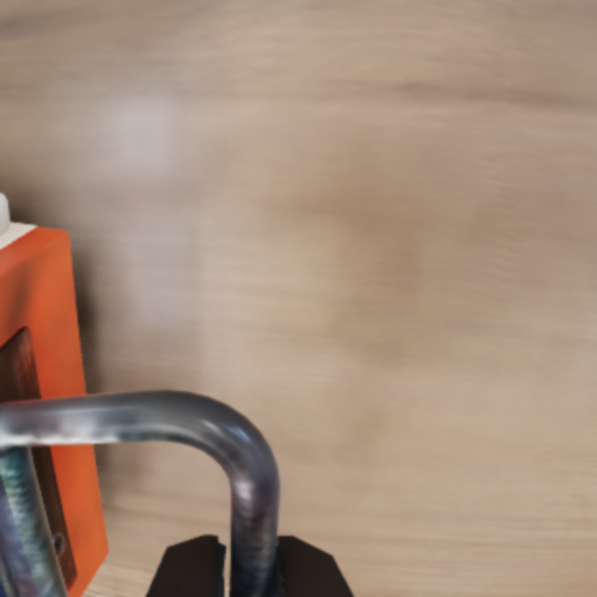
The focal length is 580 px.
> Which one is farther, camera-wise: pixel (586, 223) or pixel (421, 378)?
Pixel (421, 378)
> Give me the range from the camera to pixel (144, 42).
12.2 cm
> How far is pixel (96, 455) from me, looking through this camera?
18.3 cm
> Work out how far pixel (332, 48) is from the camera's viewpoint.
12.1 cm
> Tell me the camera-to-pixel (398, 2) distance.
11.5 cm
